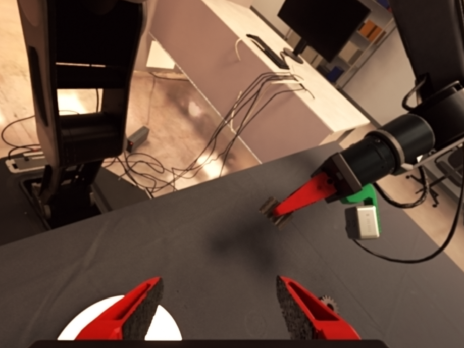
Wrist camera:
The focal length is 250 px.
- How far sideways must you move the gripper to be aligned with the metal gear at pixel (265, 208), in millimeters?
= 58 to the right
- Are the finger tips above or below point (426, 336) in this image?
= above
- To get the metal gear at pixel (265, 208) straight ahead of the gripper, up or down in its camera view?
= up
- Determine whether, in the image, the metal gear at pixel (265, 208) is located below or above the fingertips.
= above
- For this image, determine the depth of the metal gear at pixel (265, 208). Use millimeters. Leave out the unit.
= 321
